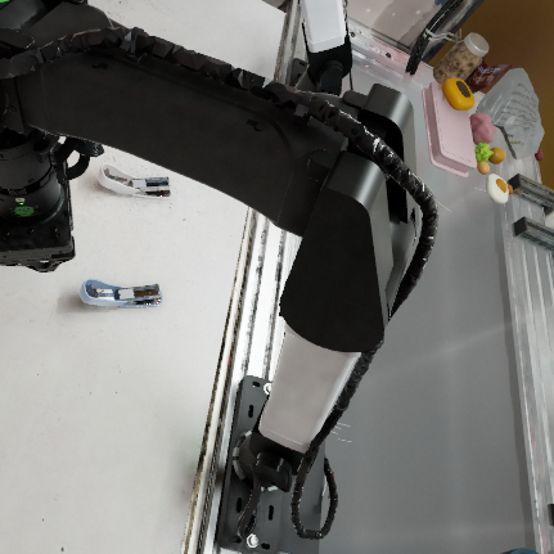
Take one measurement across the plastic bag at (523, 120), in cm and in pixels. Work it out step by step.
Physical size ≈ 15.0 cm
Endpoints: (494, 85), (540, 140)
Size in pixels = √((540 − 494)² + (140 − 85)²) = 72 px
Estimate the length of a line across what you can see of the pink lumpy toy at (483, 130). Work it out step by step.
Physical size ≈ 6.0 cm
Endpoints: (481, 113), (486, 143)
Size in pixels = √((486 − 481)² + (143 − 113)²) = 30 px
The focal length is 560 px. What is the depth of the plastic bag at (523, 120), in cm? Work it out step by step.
Depth = focal length × physical size ÷ size in pixels = 560 × 15.0 ÷ 72 = 116.7 cm
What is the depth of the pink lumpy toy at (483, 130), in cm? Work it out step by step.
Depth = focal length × physical size ÷ size in pixels = 560 × 6.0 ÷ 30 = 112.0 cm
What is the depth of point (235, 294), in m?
0.781
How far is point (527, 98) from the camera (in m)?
1.140
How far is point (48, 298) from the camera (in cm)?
66.3
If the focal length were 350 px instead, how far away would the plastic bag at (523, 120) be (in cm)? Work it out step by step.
Depth = focal length × physical size ÷ size in pixels = 350 × 15.0 ÷ 72 = 72.9 cm
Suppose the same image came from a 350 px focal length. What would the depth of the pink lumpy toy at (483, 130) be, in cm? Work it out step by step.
Depth = focal length × physical size ÷ size in pixels = 350 × 6.0 ÷ 30 = 70.0 cm
